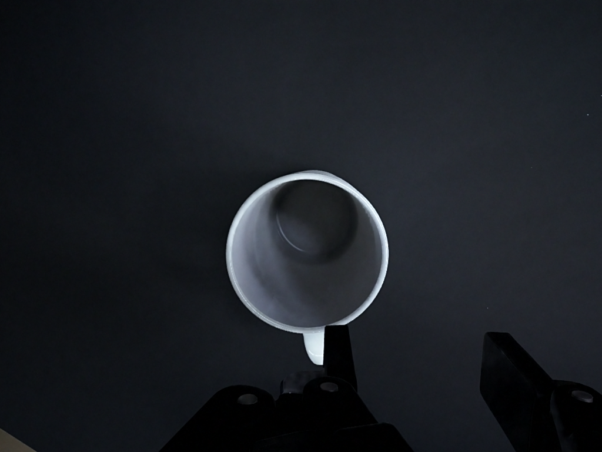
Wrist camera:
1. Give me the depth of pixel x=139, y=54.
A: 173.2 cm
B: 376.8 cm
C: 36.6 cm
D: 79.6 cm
C
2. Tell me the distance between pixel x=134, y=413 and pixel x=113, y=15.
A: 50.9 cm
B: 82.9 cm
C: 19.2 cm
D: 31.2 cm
D
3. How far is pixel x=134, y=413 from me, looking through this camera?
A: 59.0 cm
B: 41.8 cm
B
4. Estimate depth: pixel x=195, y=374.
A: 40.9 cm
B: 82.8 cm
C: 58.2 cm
A
